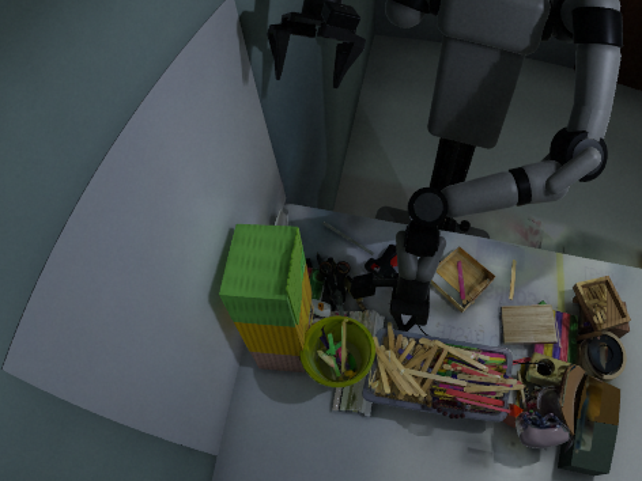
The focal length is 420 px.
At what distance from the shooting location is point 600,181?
1.943 m

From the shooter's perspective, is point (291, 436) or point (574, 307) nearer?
point (291, 436)

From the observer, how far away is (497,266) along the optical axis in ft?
2.844

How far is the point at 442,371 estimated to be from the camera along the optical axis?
685 millimetres

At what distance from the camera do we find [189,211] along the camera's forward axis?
1.693ft

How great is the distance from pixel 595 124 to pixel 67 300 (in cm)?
73.3

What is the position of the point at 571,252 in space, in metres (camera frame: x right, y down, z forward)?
(1.165, 0.050, 1.709)

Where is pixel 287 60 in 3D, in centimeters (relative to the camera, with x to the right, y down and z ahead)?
(-7.6, -38.2, 83.6)

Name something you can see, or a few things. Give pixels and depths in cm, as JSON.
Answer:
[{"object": "green-yellow block", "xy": [250, 277], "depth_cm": 60.2}, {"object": "box", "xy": [590, 453], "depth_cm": 57.5}, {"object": "green plastic bowl", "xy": [366, 343], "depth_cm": 71.2}]

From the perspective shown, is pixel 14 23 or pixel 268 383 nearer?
pixel 14 23

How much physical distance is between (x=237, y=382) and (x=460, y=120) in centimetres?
72.2

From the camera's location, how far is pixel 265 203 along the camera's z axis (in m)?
0.845

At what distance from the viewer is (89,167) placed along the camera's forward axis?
31.4 centimetres

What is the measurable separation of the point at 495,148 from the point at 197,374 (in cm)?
200.4

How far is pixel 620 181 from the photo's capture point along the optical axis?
1.939 metres

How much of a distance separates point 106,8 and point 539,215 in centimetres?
198.2

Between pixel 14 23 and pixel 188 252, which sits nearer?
pixel 14 23

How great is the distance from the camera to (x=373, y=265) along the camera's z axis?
34.14 inches
